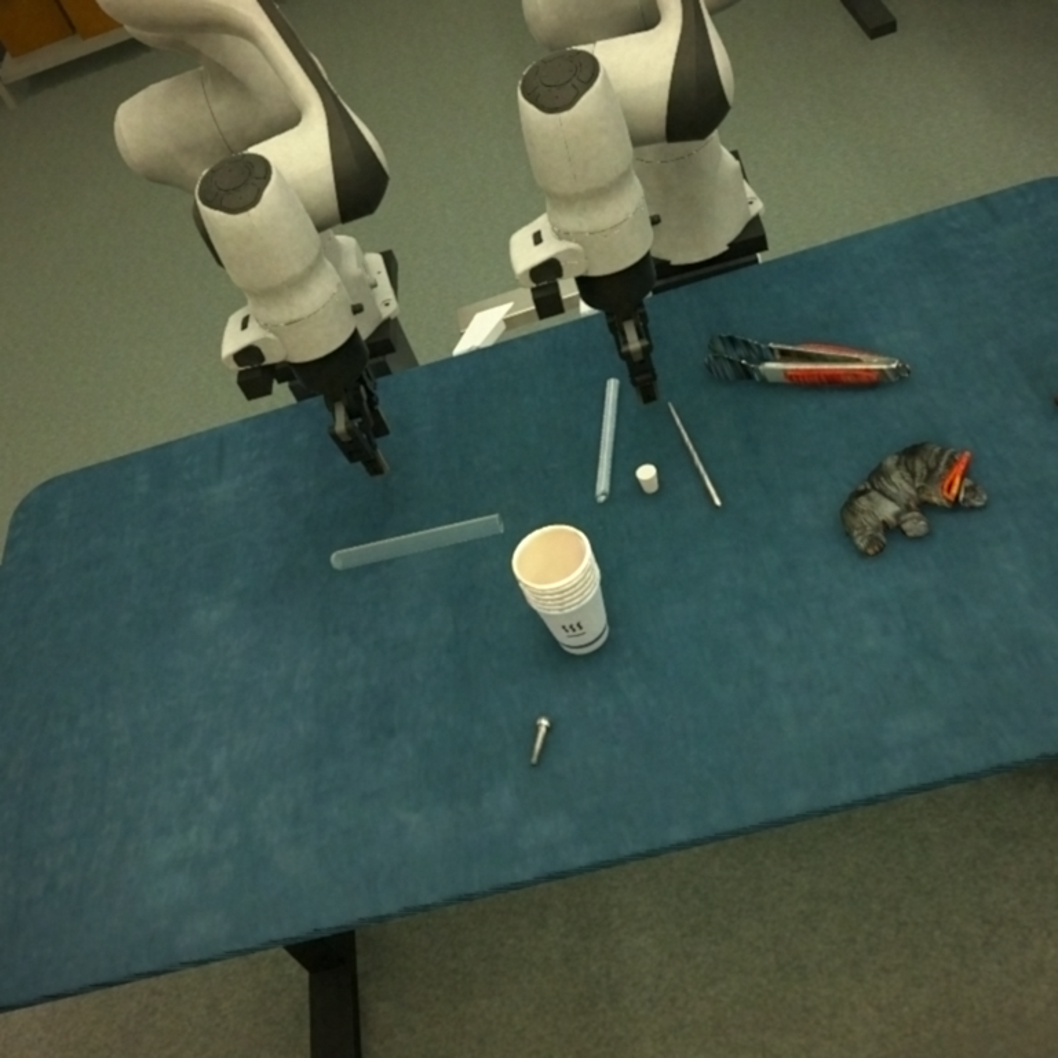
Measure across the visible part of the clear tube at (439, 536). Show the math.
True size ≈ 20.2 cm
Edges: (330, 562), (502, 522)
Size in pixels = √((502 − 330)² + (562 − 522)²) = 177 px
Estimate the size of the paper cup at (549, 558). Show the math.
True size ≈ 7.3 cm
Edges: (514, 558), (588, 558)
Size in pixels = 588 − 514 = 74 px
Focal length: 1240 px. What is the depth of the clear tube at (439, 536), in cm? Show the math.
Depth = focal length × true size / size in pixels = 1240 × 20.2 / 177 = 141.5 cm
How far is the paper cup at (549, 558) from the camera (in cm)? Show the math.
Depth = focal length × true size / size in pixels = 1240 × 7.3 / 74 = 122.3 cm
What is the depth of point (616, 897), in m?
1.859
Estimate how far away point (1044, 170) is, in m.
2.666
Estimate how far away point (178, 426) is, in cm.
295.2
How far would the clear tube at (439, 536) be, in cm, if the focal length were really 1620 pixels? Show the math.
Depth = focal length × true size / size in pixels = 1620 × 20.2 / 177 = 184.9 cm
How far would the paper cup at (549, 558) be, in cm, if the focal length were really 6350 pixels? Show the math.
Depth = focal length × true size / size in pixels = 6350 × 7.3 / 74 = 626.4 cm
